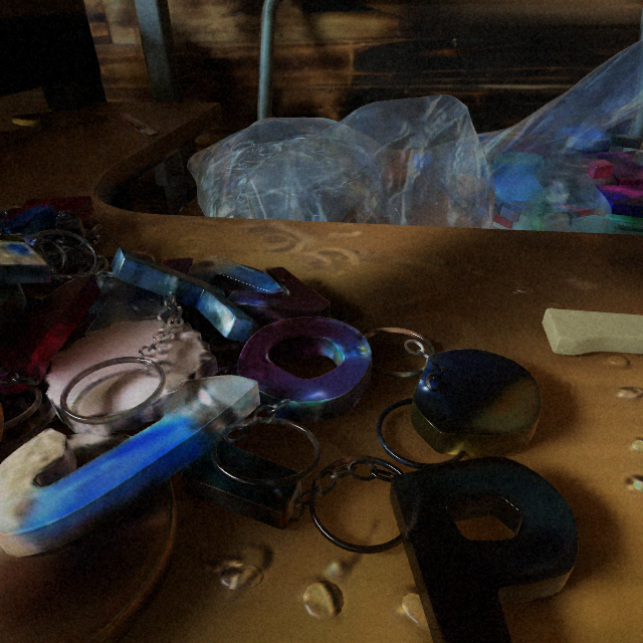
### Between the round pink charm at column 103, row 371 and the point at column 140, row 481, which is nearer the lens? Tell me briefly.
Closer: the point at column 140, row 481

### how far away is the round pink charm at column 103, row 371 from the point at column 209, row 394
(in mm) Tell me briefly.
approx 34 millimeters

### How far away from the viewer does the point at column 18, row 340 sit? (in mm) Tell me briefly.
Depth: 138 millimeters.

